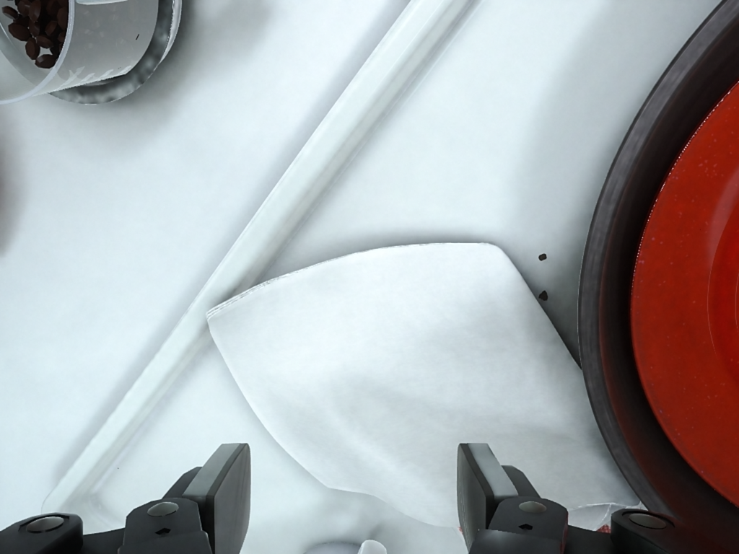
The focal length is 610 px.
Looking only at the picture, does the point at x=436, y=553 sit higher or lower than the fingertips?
In the picture, the point at x=436, y=553 appears lower than the fingertips.
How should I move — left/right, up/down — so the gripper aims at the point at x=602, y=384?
9.6cm to the right and 0.4cm up in the gripper's own frame.
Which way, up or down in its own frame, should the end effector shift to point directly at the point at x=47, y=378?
In the tool frame, pointing straight at the point at x=47, y=378 requires the gripper to move down.
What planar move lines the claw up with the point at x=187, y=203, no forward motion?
Jog 9.3cm to the left and 8.3cm up.
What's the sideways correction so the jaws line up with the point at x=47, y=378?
It comes to 20.2cm to the left.
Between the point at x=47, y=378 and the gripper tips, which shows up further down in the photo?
In the photo, the gripper tips appear further down.
